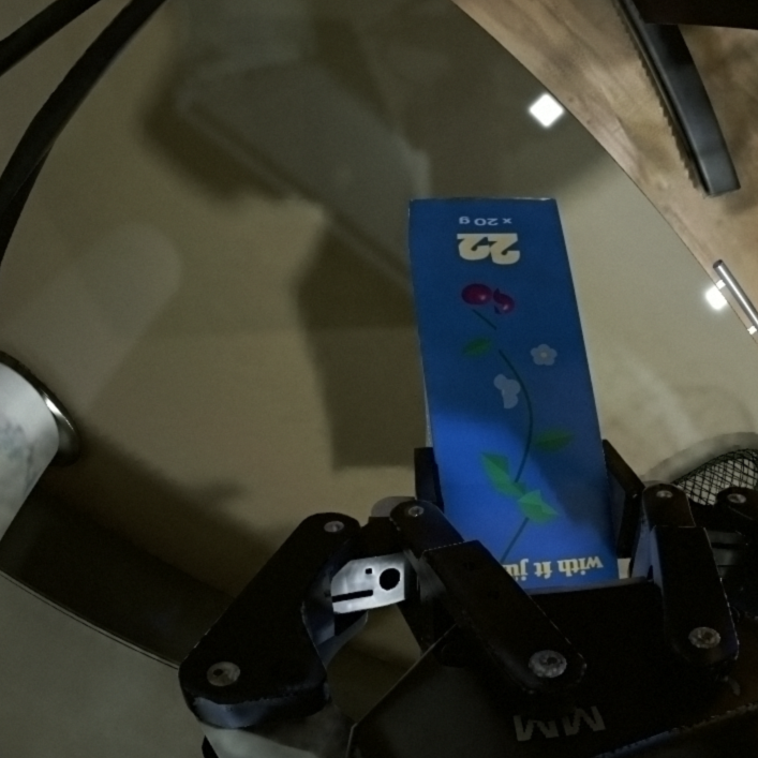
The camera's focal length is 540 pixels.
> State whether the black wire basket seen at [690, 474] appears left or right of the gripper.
right
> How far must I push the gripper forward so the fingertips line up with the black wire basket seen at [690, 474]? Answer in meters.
0.238 meters
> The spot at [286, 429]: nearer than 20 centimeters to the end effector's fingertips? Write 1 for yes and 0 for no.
0
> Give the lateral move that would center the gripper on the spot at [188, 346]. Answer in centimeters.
left 20.0 centimeters
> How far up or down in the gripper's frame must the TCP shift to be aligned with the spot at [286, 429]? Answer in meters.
down 0.081 meters
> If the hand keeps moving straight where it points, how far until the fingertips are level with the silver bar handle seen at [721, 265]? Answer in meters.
0.303 meters
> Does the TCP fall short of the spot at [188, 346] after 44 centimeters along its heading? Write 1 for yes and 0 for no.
0
